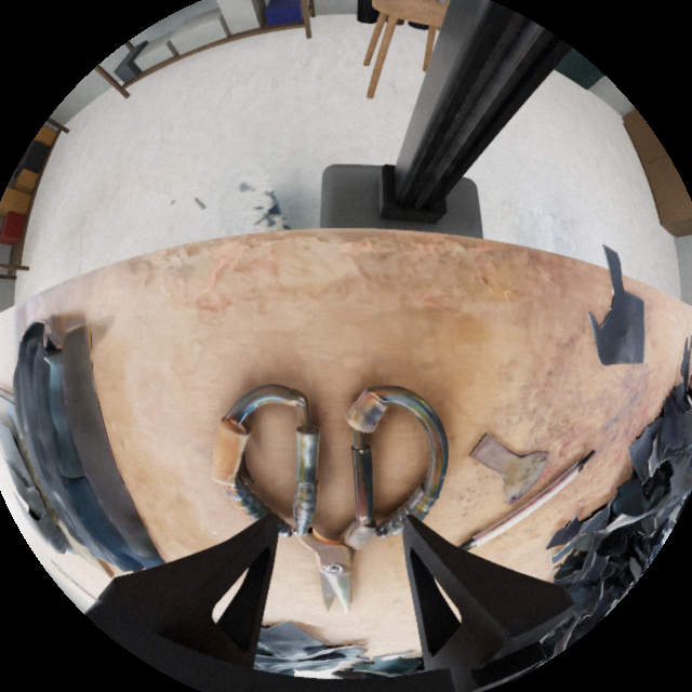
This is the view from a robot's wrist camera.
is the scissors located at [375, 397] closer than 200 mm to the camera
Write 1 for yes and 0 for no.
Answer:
1
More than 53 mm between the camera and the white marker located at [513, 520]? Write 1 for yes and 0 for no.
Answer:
1
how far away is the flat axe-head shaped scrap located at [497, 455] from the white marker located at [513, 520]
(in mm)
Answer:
66 mm
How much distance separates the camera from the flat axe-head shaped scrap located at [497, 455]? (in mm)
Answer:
132 mm
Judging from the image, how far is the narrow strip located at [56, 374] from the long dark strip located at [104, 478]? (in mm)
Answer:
95 mm
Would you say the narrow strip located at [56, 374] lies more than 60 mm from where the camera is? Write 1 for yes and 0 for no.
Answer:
1
